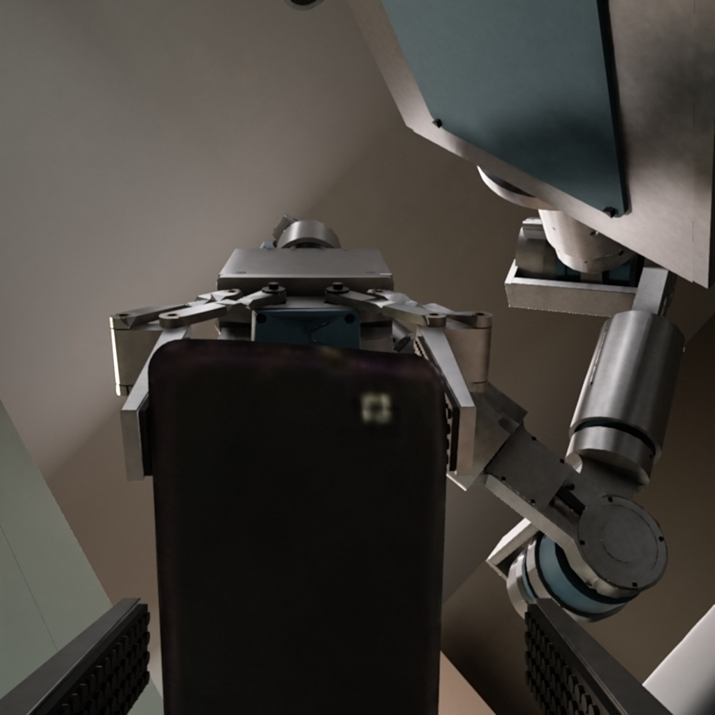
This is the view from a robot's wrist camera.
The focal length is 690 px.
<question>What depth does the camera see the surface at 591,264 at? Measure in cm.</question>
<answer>65.5</answer>
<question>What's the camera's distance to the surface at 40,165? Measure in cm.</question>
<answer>166.0</answer>
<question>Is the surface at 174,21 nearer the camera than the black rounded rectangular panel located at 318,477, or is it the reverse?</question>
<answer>black rounded rectangular panel located at 318,477</answer>
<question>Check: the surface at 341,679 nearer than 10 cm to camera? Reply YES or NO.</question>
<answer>NO</answer>
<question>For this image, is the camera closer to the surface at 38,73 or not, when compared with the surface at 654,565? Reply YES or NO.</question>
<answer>NO</answer>
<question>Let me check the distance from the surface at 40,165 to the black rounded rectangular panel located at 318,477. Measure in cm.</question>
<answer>171.8</answer>
